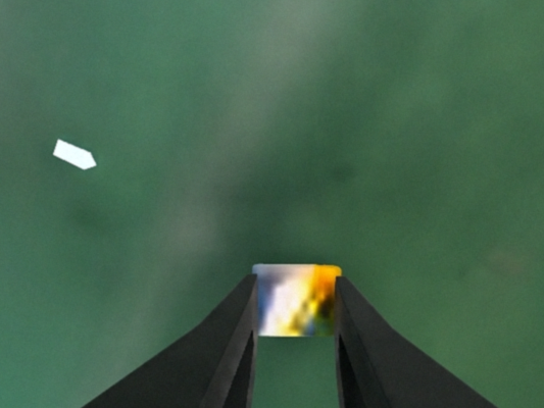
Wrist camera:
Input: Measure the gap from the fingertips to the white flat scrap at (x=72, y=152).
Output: approx 0.079 m
